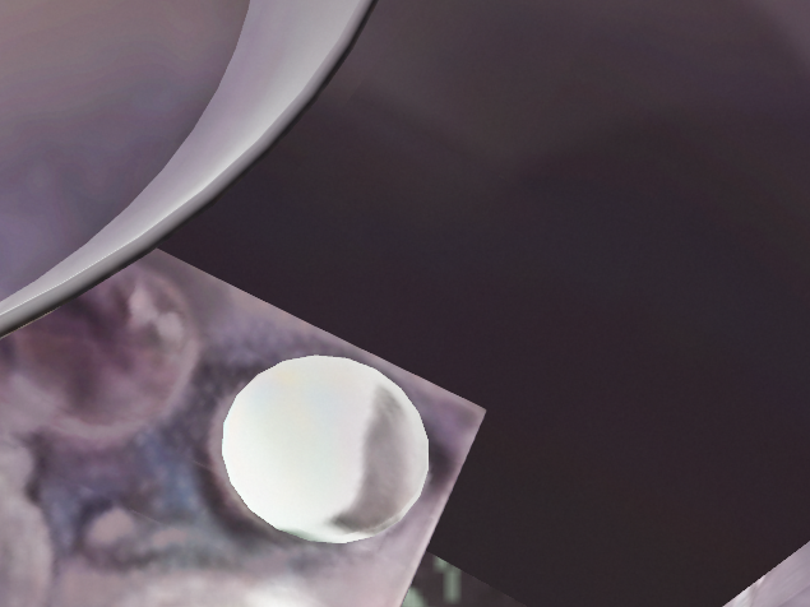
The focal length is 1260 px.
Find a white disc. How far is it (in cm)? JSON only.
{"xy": [369, 469], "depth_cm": 64.4}
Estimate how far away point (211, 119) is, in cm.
51.4
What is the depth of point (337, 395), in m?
0.655
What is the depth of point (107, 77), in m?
0.516
